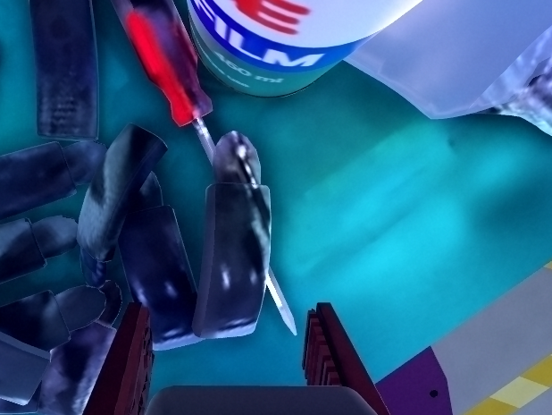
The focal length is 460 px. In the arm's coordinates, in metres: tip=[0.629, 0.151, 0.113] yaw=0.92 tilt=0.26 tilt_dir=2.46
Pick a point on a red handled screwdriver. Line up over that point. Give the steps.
Red handled screwdriver: pixel (148, 37)
Spot straight below the gripper: (223, 285)
Gap right in the image: about -0.028 m
Gap up in the image: about 0.096 m
Image right, in the arm's axes = (cos(yaw), sin(yaw)) = (cos(0.92), sin(0.92)) = (0.606, 0.796)
Image up, in the arm's axes = (-sin(yaw), cos(yaw)) = (-0.796, 0.606)
Move = gap right * image right + gap up * image up = -0.028 * (0.606, 0.796) + 0.096 * (-0.796, 0.606) = (-0.093, 0.036) m
New position = tip + move = (0.629, 0.151) + (-0.093, 0.036) = (0.536, 0.187) m
Length of the move = sqrt((-0.093)^2 + 0.036^2) = 0.100 m
Lined up already (within 0.02 m)? 0.100 >= 0.02, so no
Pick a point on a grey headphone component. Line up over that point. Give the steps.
Grey headphone component: pixel (238, 162)
Spot straight below the gripper: (223, 285)
Gap right in the image: about 0.007 m
Gap up in the image: about 0.049 m
Image right, in the arm's axes = (cos(yaw), sin(yaw)) = (cos(0.92), sin(0.92)) = (0.606, 0.796)
Image up, in the arm's axes = (-sin(yaw), cos(yaw)) = (-0.796, 0.606)
Move = gap right * image right + gap up * image up = 0.007 * (0.606, 0.796) + 0.049 * (-0.796, 0.606) = (-0.035, 0.035) m
New position = tip + move = (0.629, 0.151) + (-0.035, 0.035) = (0.594, 0.186) m
Length of the move = sqrt((-0.035)^2 + 0.035^2) = 0.049 m
Lined up already (within 0.02 m)? 0.049 >= 0.02, so no
